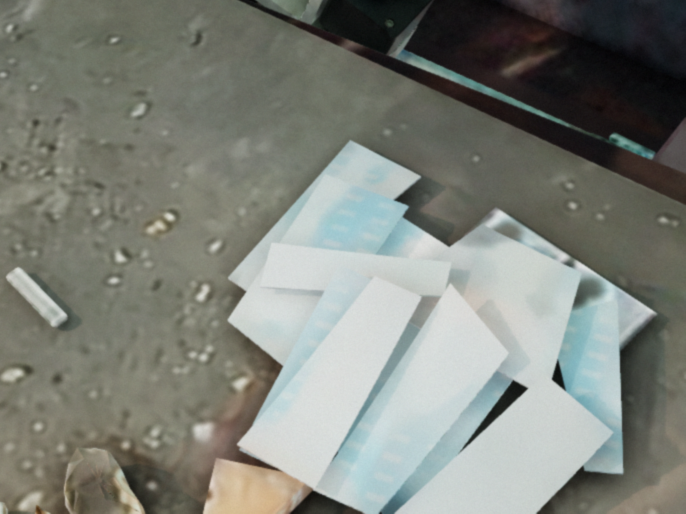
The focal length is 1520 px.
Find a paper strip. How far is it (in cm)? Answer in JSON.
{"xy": [454, 334], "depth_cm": 33.0}
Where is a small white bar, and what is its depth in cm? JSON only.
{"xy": [51, 308], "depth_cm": 35.5}
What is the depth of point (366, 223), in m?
0.357
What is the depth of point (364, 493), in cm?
31.3
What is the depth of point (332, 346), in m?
0.330
